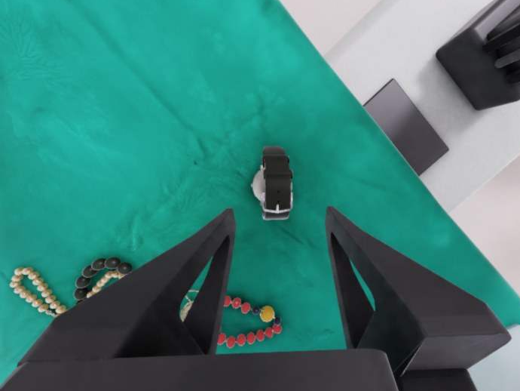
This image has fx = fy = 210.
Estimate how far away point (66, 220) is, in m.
0.209
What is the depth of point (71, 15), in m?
0.182
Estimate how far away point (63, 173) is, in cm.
20.0
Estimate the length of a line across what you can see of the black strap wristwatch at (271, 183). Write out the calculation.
Real size ~ 6.0 cm
Edges: (271, 219), (272, 145)
Size in pixels = sqrt((272 - 271)**2 + (219 - 145)**2) = 74 px
